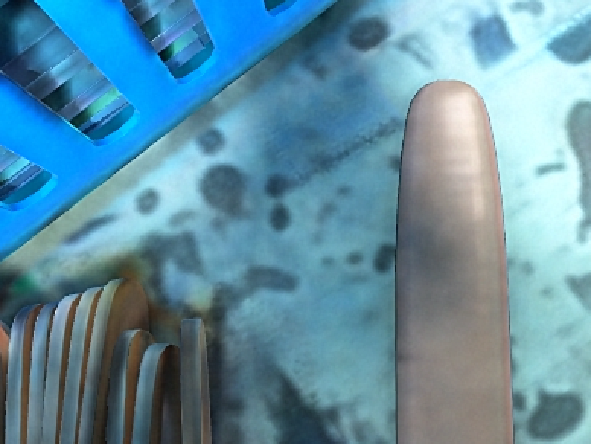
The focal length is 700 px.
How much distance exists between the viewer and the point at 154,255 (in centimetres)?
14.4

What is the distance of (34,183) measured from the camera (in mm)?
146

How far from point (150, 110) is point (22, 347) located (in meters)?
0.045

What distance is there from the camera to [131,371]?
0.121m

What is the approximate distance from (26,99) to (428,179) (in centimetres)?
6.9

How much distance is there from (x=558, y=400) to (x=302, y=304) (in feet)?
0.170

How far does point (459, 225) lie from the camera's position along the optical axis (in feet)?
0.428

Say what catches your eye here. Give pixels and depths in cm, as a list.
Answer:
- brown strip (463, 244): 12.9 cm

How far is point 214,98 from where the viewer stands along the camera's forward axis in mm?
151

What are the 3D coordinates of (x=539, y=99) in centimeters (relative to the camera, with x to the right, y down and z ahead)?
(5.1, -2.5, 13.9)

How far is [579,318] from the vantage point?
0.410ft

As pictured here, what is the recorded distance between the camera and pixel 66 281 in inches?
5.72

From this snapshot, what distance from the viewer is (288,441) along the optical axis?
12.9 cm

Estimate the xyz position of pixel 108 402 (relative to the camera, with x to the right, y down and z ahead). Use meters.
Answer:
(-0.029, 0.029, 0.117)
